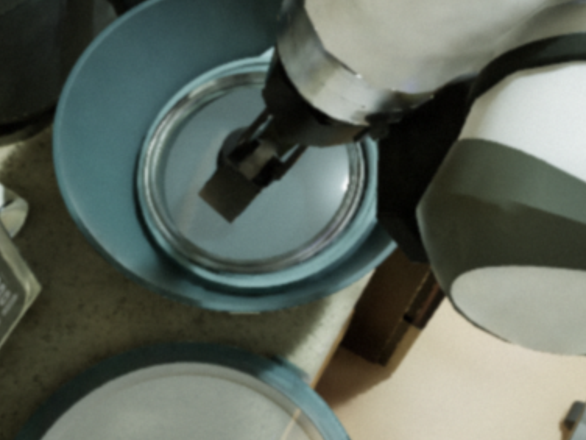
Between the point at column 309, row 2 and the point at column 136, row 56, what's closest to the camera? The point at column 309, row 2.
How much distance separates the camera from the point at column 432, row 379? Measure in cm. ~161.1 cm.
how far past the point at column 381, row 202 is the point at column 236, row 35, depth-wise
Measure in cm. ~34.8 cm.
